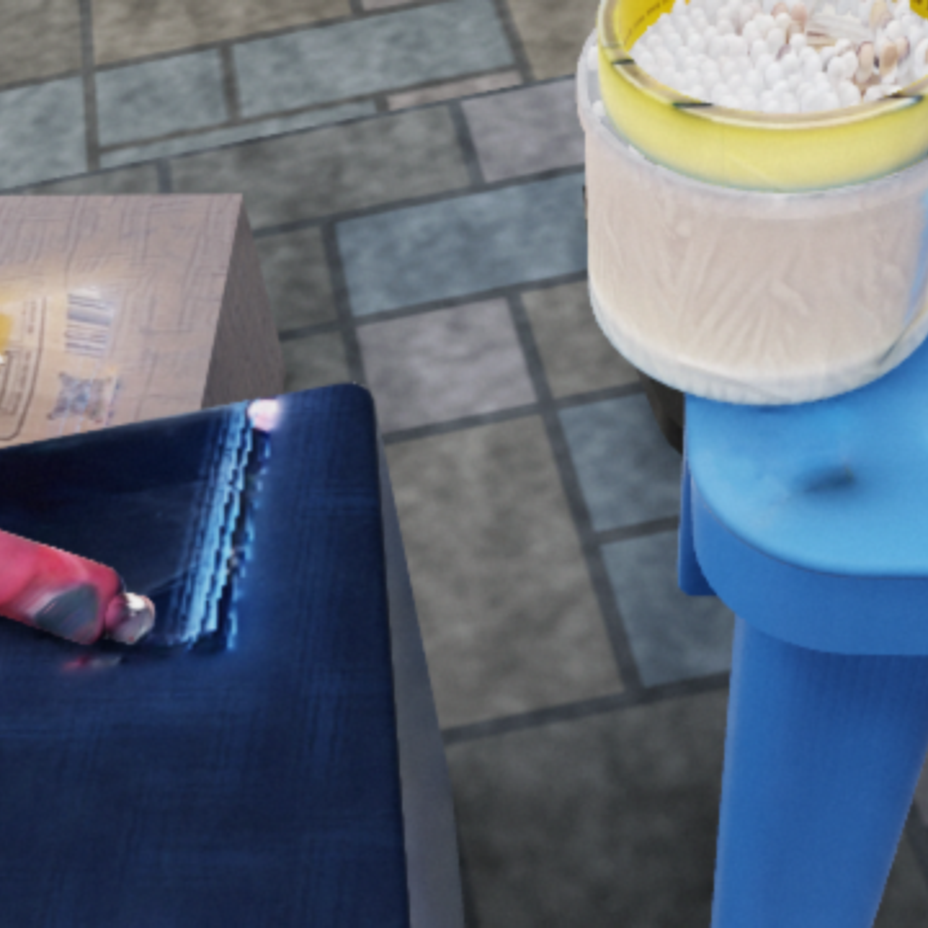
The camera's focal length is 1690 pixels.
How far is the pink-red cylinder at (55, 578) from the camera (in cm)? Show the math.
Real size ≈ 3.0 cm
Edge pixels: (38, 628), (65, 551)
Apparent size = sqrt((65 - 38)^2 + (628 - 551)^2) = 82 px
Depth = focal length * real size / apparent size = 1690 * 3.0 / 82 = 61.8 cm
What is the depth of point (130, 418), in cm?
94.0
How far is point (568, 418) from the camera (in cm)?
111.1
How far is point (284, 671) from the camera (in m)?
0.611
